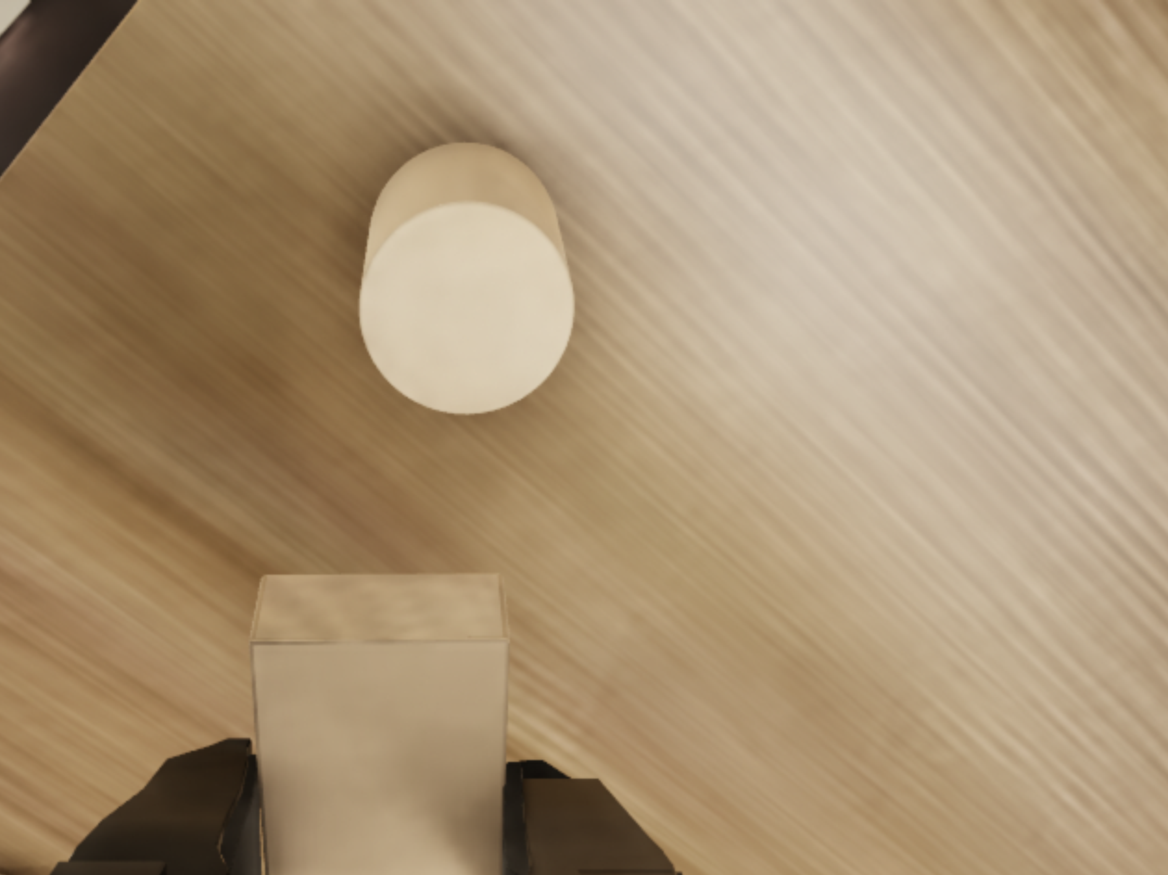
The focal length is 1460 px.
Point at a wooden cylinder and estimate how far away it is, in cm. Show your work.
Pixel: (490, 297)
Edge pixels: (361, 278), (571, 278)
Apparent size = 571 − 361 = 210 px
True size ≈ 2.7 cm
Distance from the camera = focal length × true size ÷ apparent size = 1460 × 2.7 ÷ 210 = 18.8 cm
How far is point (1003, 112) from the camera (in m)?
0.21
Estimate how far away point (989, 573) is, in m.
0.24
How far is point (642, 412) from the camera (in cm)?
23.0
